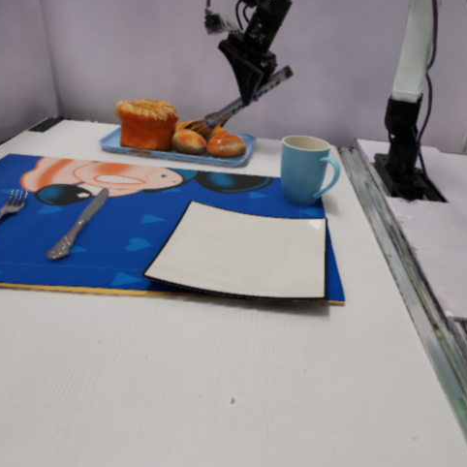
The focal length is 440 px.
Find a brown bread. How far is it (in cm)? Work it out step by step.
Pixel: (140, 132)
Opposite edges: (121, 126), (175, 126)
Apparent span = 175 - 121 = 54 px
Real span ~ 10.5 cm
Distance = focal length * real span / apparent span = 440 * 10.5 / 54 = 85.6 cm
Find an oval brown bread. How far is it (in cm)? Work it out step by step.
Pixel: (230, 147)
Opposite edges: (206, 145), (244, 145)
Apparent span = 244 - 206 = 38 px
Real span ~ 8.2 cm
Distance = focal length * real span / apparent span = 440 * 8.2 / 38 = 94.9 cm
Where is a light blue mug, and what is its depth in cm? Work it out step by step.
Pixel: (301, 167)
Opposite edges: (310, 136), (310, 204)
Apparent span = 204 - 136 = 68 px
Real span ~ 12.1 cm
Distance = focal length * real span / apparent span = 440 * 12.1 / 68 = 78.3 cm
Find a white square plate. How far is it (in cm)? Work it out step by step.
Pixel: (240, 270)
Opposite edges: (164, 242), (327, 263)
Apparent span = sqrt((327 - 164)**2 + (263 - 242)**2) = 164 px
Real span ~ 21.8 cm
Distance = focal length * real span / apparent span = 440 * 21.8 / 164 = 58.5 cm
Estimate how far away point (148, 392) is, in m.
0.396
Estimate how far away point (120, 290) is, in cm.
51.2
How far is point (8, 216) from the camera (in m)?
0.628
